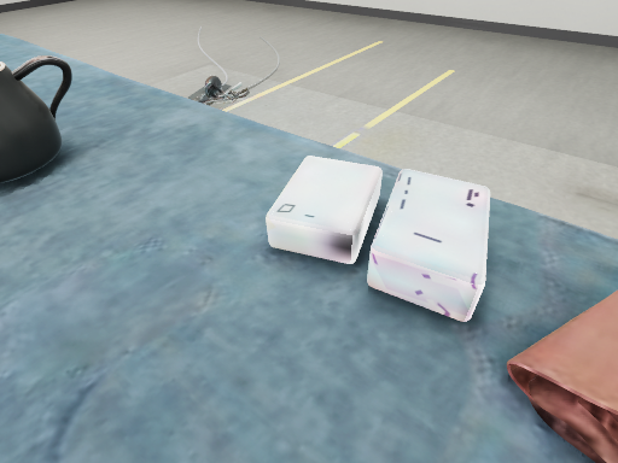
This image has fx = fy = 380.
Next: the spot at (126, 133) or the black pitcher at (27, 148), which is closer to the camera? The black pitcher at (27, 148)
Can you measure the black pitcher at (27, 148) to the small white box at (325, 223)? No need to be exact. 23 cm
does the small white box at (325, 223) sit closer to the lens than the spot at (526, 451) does No
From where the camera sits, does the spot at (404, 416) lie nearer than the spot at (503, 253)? Yes
